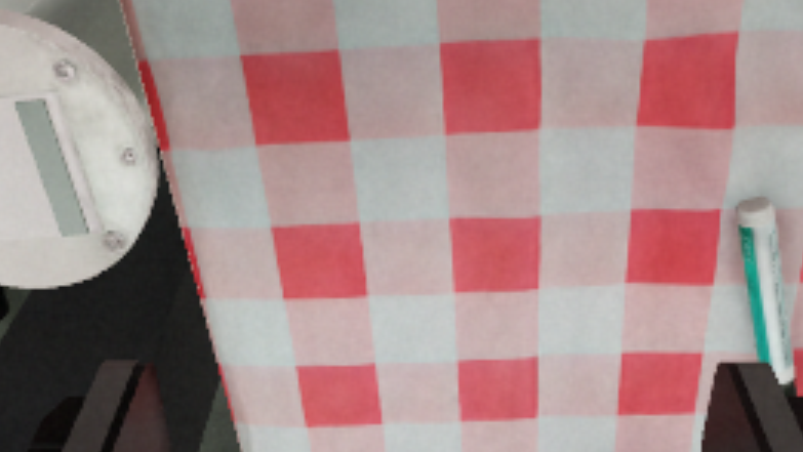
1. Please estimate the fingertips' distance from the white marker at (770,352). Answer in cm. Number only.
35.2
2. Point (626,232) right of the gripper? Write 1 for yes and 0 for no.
1
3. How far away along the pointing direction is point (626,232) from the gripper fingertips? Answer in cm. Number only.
26.8
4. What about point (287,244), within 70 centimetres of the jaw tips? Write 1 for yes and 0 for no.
1
